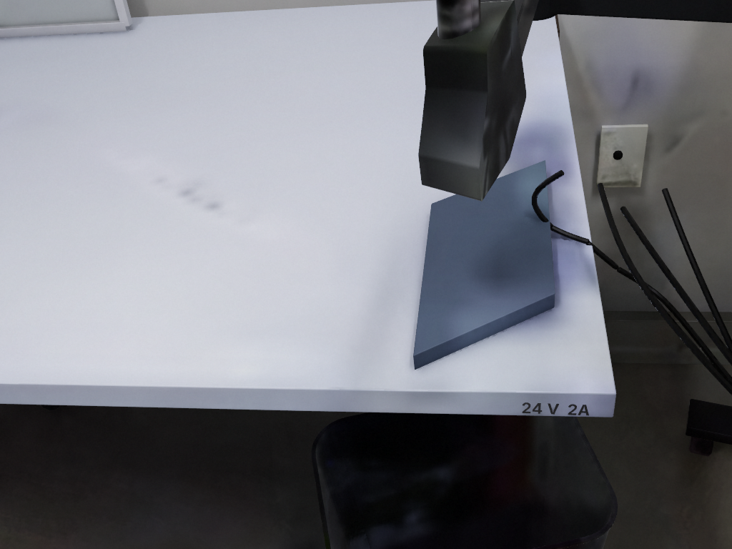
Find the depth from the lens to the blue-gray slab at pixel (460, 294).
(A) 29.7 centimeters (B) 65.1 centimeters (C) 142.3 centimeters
B
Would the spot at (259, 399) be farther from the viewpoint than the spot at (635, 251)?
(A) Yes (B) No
B
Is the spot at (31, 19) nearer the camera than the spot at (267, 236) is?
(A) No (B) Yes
A
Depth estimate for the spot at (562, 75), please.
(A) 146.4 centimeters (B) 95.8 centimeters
B
